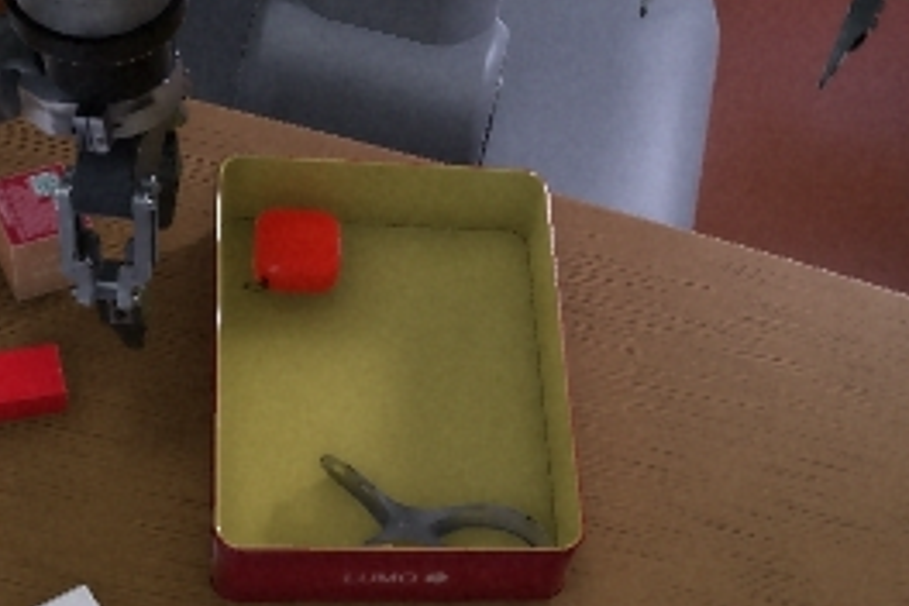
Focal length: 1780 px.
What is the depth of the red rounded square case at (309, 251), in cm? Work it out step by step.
Physical span ≈ 4.6 cm
Edges: (254, 251), (340, 251)
Span in pixels = 340 - 254 = 86 px
Distance from the camera = focal length * physical span / span in pixels = 1780 * 4.6 / 86 = 95.2 cm
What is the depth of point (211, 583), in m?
0.871
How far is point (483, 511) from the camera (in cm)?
91.1
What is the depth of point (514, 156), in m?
1.462
